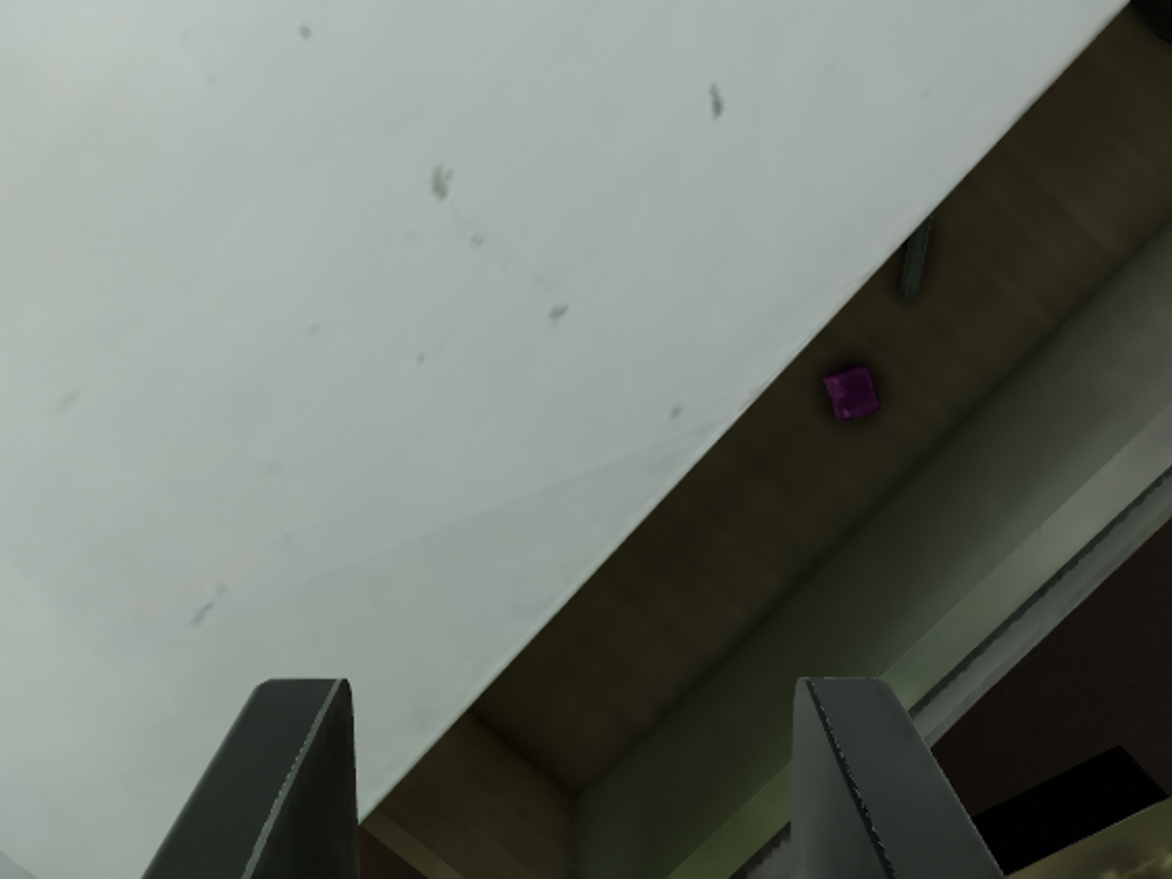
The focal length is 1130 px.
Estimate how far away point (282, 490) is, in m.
0.306
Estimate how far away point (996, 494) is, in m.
0.468
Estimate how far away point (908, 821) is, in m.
0.063
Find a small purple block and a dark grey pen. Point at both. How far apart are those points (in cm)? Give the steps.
Small purple block: pixel (850, 384), depth: about 53.3 cm
Dark grey pen: pixel (910, 269), depth: about 52.4 cm
Gap across the image: about 5.9 cm
Depth gap = 53.3 - 52.4 = 0.9 cm
Total distance = sqrt(gap across the image^2 + depth gap^2) = sqrt(5.9^2 + 0.9^2) = 6.0 cm
